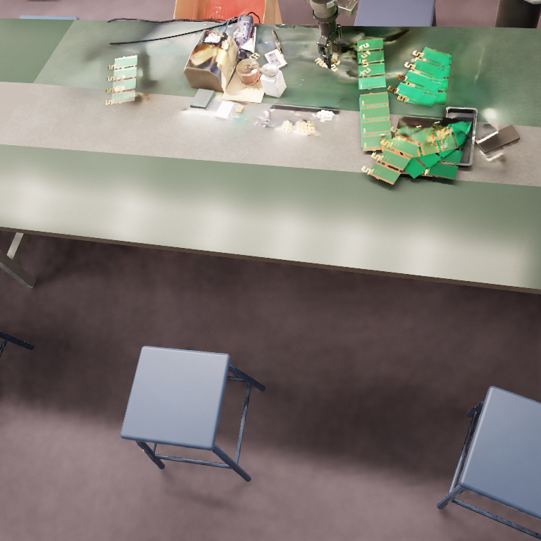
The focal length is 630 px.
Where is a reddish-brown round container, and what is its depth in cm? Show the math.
Position in the image: (245, 72)
Edge pixels: (244, 59), (253, 85)
Apparent size = √((253 − 244)² + (85 − 59)²) = 28 px
Real size ≈ 8.8 cm
Depth = focal length × real size ÷ apparent size = 630 × 8.8 ÷ 28 = 198.0 cm
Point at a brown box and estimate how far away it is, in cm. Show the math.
Position in the image: (210, 53)
Edge pixels: (191, 52), (233, 70)
Apparent size = √((233 − 191)² + (70 − 52)²) = 46 px
Real size ≈ 14.7 cm
Depth = focal length × real size ÷ apparent size = 630 × 14.7 ÷ 46 = 201.3 cm
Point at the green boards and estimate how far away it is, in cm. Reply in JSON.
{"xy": [427, 145], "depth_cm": 174.7}
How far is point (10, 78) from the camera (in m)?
2.20
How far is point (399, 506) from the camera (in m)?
2.07
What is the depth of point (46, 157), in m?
2.01
